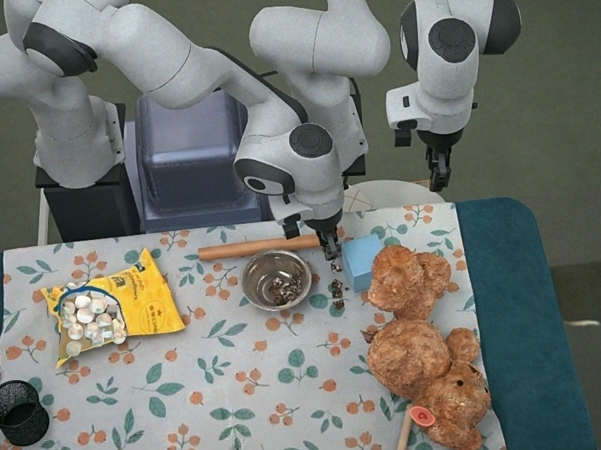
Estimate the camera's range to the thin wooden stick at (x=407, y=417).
6.7 feet.
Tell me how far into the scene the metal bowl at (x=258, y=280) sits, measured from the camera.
7.3 feet.
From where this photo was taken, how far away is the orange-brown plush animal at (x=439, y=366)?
6.5 feet.
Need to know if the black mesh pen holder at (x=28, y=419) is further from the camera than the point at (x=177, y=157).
No.
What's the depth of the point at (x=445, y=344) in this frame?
6.6 feet.
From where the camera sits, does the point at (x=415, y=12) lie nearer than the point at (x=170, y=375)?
Yes.
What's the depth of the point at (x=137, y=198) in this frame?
9.1 feet.
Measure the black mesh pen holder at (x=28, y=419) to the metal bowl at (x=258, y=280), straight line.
1.6 feet.
